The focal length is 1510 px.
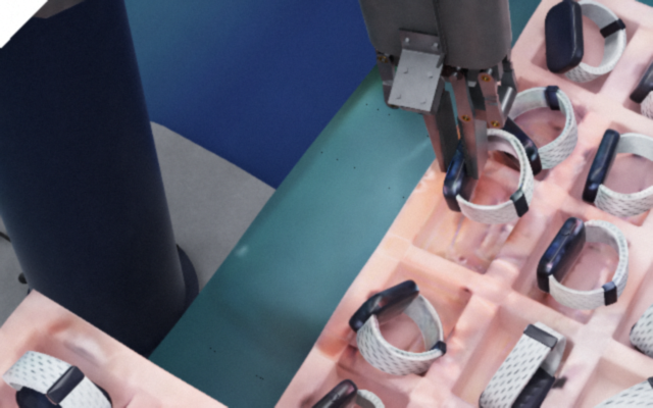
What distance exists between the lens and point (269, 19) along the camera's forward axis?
84.89 inches

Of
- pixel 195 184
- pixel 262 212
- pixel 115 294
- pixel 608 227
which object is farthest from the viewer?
pixel 195 184

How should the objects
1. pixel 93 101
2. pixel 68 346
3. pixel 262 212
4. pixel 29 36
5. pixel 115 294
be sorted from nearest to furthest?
pixel 68 346 < pixel 262 212 < pixel 29 36 < pixel 93 101 < pixel 115 294

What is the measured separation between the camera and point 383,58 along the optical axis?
3.072 feet

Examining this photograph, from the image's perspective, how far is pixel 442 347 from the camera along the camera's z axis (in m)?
0.996

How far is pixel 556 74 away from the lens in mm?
1155

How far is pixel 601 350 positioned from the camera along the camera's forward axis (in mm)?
999

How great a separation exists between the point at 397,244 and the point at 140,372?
0.255m

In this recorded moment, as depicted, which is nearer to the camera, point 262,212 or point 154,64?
point 262,212

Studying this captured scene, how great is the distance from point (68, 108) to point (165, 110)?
0.694m

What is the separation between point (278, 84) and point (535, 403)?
3.786 feet

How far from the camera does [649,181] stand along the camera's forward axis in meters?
1.098

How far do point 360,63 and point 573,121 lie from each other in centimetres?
104.8

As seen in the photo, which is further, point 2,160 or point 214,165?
point 214,165

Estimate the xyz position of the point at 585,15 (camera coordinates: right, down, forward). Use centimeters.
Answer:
(19.8, -14.4, 115.6)

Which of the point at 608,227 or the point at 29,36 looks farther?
the point at 29,36

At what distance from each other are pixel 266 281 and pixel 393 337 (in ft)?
0.352

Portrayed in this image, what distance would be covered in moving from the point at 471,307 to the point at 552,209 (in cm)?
9.9

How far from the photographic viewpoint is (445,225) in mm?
1079

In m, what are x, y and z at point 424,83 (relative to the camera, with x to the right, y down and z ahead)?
(0.058, -0.071, 0.895)

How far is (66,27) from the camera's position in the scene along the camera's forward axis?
1.299m

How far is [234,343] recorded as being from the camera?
105.3cm

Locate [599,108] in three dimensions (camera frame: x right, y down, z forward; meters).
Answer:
(0.200, -0.070, 1.107)
